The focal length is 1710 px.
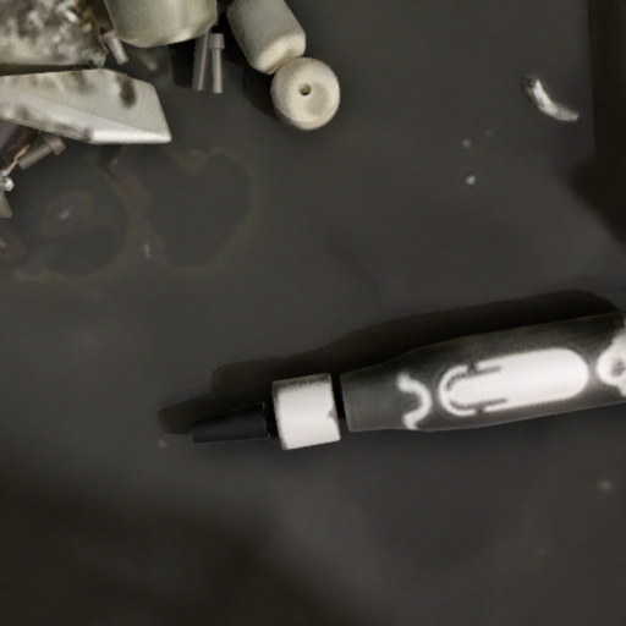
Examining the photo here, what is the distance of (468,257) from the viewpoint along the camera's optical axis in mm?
433

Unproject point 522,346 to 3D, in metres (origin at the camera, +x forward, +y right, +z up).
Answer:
(0.407, 0.050, -0.008)

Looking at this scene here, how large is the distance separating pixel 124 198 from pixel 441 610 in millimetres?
132

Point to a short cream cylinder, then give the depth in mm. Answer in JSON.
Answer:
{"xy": [303, 69], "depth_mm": 435}

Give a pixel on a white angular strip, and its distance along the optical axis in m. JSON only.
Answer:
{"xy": [111, 109], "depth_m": 0.428}

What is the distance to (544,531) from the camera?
419mm

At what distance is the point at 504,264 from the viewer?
0.43 metres

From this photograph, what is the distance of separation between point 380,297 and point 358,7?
77 millimetres

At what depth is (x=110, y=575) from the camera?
0.42 m

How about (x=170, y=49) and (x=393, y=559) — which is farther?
(x=170, y=49)

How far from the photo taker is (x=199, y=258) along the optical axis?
0.44 meters

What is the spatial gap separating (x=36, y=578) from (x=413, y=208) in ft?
0.43

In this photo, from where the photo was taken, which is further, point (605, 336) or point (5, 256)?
point (5, 256)

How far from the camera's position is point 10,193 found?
17.41 inches

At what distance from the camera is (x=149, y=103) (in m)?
0.44

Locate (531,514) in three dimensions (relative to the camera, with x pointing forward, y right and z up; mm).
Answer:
(420, 54, -49)

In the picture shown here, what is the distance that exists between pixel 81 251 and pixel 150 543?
0.08 meters

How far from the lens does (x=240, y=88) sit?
0.45 m
